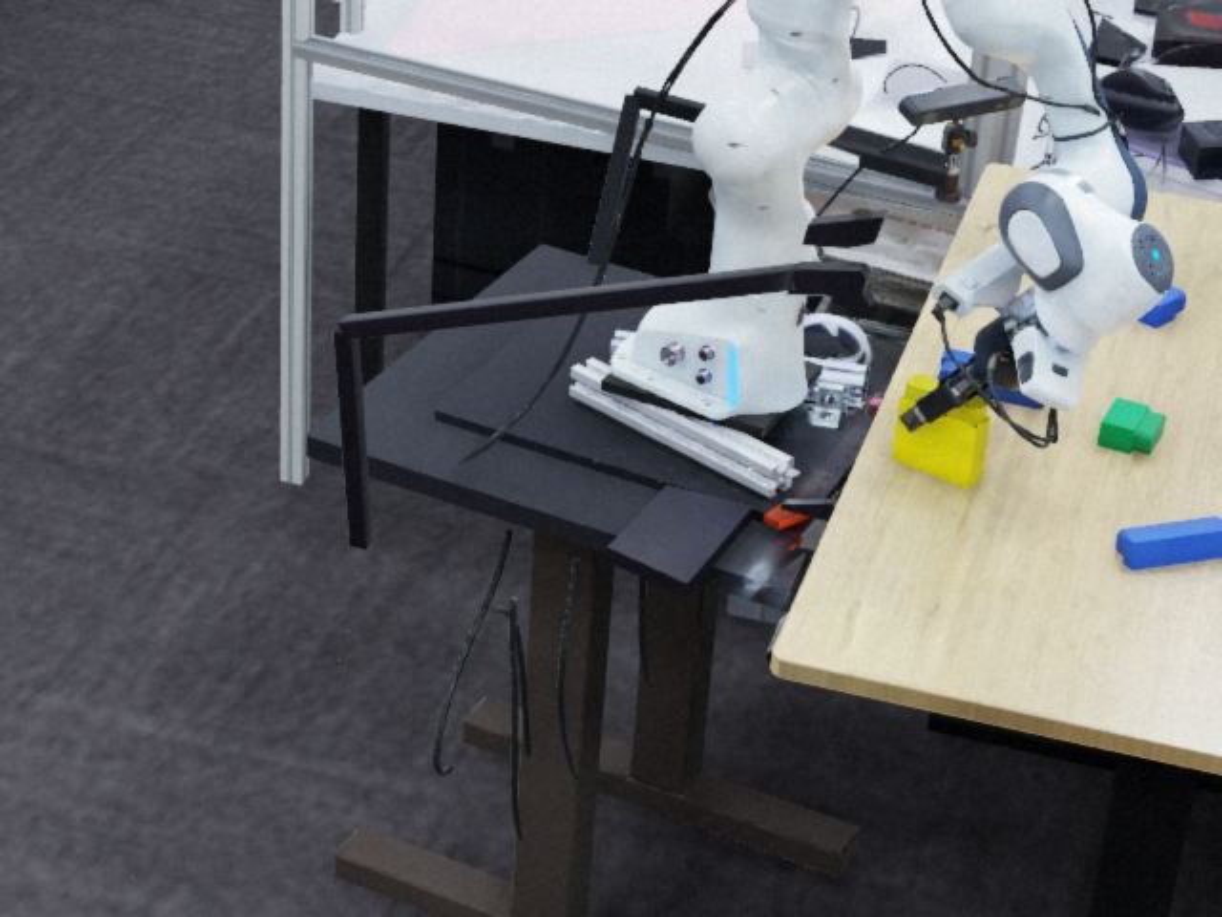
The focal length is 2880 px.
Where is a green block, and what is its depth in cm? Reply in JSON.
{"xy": [1123, 425], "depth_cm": 314.6}
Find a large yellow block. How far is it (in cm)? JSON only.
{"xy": [930, 455], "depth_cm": 308.0}
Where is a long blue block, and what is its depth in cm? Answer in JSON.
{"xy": [1190, 541], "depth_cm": 295.6}
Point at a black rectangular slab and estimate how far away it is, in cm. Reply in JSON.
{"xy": [694, 526], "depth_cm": 309.0}
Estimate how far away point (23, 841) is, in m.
3.688
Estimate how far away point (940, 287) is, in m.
2.915
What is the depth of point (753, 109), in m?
2.985
